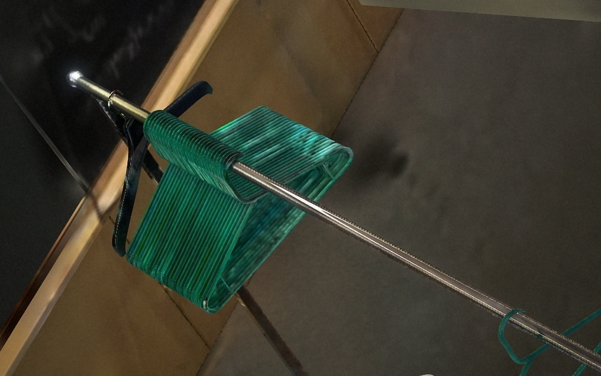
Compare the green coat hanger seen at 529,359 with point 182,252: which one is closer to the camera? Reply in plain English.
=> Of the green coat hanger seen at 529,359 and point 182,252, the lower depth value goes to the green coat hanger seen at 529,359.
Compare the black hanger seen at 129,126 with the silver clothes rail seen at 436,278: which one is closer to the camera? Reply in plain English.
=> Of the black hanger seen at 129,126 and the silver clothes rail seen at 436,278, the lower depth value goes to the silver clothes rail.
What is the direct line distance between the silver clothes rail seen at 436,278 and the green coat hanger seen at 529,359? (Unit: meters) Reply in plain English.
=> A string stretched from the silver clothes rail seen at 436,278 to the green coat hanger seen at 529,359 would measure 0.22 meters.
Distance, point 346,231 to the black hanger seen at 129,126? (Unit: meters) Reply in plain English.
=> The distance separating point 346,231 and the black hanger seen at 129,126 is roughly 0.71 meters.
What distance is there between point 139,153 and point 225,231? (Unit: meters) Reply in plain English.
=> The real-world distance between point 139,153 and point 225,231 is approximately 0.34 meters.
